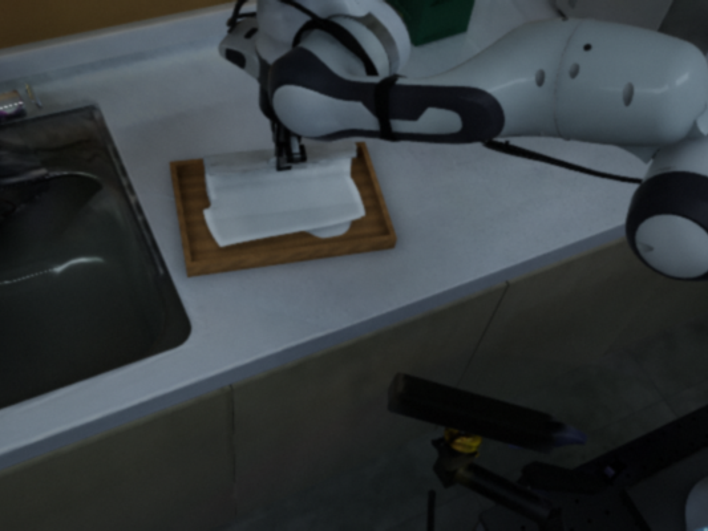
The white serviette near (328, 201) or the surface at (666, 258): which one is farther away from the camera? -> the white serviette near (328, 201)
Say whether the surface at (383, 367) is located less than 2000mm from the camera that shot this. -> yes
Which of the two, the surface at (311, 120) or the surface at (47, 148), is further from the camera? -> the surface at (47, 148)
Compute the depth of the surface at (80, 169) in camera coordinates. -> 1217mm
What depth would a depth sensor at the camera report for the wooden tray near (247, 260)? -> 1114mm
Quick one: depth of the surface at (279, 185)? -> 1181mm
